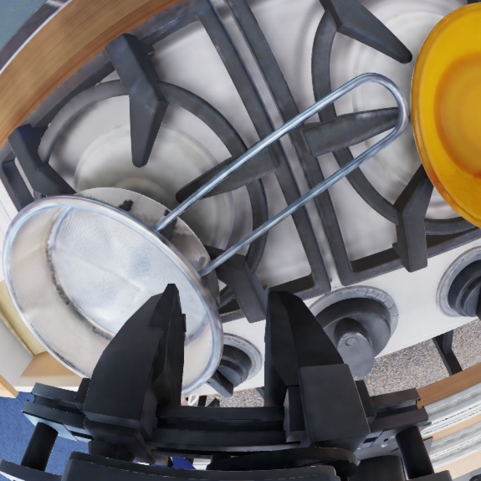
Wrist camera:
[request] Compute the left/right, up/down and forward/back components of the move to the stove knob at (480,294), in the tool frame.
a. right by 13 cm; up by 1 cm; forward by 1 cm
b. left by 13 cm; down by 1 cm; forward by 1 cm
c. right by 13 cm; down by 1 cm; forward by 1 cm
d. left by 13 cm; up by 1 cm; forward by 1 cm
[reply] c
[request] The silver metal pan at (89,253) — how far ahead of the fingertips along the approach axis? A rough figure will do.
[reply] 3 cm
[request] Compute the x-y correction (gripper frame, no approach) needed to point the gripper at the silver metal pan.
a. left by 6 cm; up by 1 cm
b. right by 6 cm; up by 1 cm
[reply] a
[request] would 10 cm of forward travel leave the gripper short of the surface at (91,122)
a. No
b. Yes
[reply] a
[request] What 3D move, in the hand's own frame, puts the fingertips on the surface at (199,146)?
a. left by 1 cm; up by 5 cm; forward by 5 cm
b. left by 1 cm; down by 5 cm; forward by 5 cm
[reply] a
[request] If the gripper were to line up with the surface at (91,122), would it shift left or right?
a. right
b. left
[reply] b
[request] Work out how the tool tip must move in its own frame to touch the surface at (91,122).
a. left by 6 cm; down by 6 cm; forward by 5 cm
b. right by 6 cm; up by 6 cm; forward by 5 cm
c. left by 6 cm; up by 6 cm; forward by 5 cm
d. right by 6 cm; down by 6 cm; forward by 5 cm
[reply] c
